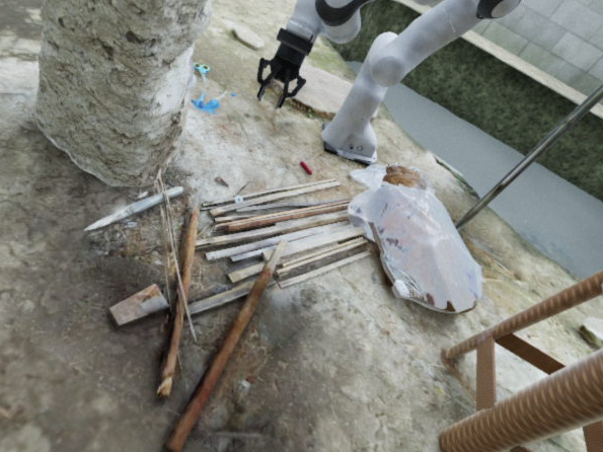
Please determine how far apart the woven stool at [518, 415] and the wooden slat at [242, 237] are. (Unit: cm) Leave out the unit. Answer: 64.7
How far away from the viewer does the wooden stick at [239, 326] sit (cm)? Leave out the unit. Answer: 80.0
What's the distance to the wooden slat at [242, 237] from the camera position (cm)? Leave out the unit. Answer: 97.2
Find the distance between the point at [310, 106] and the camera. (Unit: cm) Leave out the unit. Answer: 151.5
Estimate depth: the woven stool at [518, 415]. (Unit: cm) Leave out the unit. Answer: 72.5
